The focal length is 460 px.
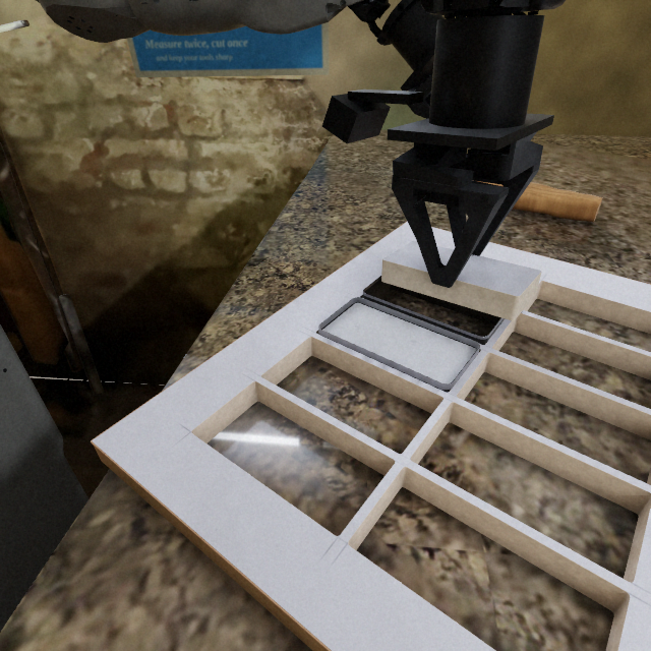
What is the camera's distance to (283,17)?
1.798 ft

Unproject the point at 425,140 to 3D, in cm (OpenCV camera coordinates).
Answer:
(5.6, -10.3, 25.8)

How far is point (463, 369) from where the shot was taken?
0.294 metres

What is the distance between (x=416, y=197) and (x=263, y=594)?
22.9 centimetres

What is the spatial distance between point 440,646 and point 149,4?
724 mm

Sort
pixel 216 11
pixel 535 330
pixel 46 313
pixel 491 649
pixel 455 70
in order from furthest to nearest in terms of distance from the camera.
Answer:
pixel 46 313, pixel 216 11, pixel 535 330, pixel 455 70, pixel 491 649

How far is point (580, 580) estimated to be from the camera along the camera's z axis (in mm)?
204

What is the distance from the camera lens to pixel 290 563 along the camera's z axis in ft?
0.668

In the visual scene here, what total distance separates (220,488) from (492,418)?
0.512 feet

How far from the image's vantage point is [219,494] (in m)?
0.231

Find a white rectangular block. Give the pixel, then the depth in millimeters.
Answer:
(509,287), 302 millimeters

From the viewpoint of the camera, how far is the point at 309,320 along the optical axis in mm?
348

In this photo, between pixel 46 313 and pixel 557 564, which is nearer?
pixel 557 564

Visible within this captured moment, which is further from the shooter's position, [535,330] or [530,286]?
[535,330]

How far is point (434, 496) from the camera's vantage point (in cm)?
23.9

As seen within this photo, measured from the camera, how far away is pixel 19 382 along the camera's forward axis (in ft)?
1.452

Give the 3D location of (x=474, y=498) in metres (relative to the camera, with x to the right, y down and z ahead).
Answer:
(0.073, 0.085, 0.226)

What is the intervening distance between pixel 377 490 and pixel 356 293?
0.597 feet
